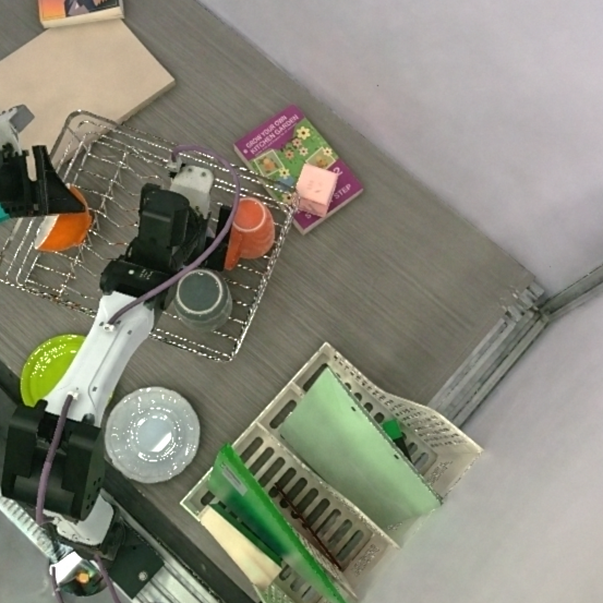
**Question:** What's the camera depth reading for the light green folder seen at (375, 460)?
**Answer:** 1.01 m

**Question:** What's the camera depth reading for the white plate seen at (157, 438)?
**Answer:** 1.23 m

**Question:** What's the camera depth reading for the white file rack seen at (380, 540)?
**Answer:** 1.12 m

